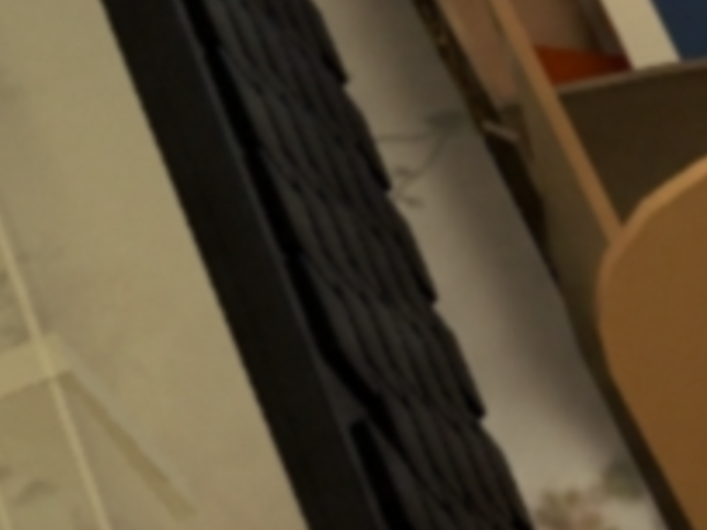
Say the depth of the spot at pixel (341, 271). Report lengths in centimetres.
60.9 cm.
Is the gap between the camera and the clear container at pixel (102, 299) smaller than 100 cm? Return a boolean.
True
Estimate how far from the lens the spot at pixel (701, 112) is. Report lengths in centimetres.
62.2 cm.
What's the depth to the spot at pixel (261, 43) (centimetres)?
64.5 cm.
